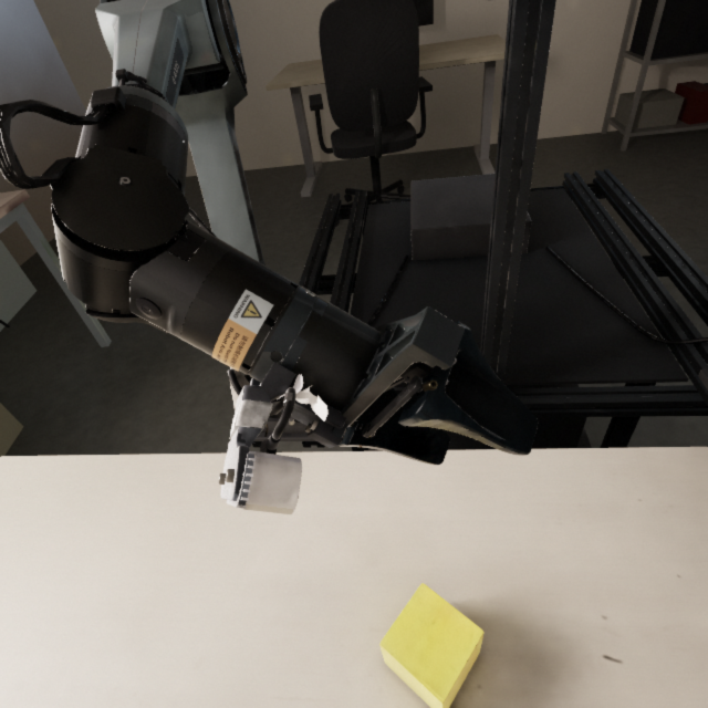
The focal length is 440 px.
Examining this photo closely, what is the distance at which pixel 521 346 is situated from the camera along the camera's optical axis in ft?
2.261

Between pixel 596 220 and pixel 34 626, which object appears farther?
pixel 596 220

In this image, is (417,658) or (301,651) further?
(301,651)

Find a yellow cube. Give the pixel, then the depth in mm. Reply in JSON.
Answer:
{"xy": [420, 658], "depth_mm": 343}

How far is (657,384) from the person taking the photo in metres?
1.530

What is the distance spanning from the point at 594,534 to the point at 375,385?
38.5 cm

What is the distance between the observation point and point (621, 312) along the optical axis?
709 mm

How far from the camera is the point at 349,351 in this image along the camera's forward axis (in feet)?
0.737

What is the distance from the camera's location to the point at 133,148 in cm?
22.9

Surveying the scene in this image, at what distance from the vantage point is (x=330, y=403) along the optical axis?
0.756 ft

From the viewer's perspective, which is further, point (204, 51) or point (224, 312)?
point (204, 51)

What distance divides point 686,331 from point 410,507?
488mm

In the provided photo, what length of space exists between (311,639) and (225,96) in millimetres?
510

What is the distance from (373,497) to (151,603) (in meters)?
0.258

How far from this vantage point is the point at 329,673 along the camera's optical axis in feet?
1.291

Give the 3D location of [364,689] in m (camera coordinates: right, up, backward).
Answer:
(0.009, -0.290, -0.381)

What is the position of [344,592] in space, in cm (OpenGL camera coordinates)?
(-0.9, -23.9, -44.3)

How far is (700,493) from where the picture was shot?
47.1 cm
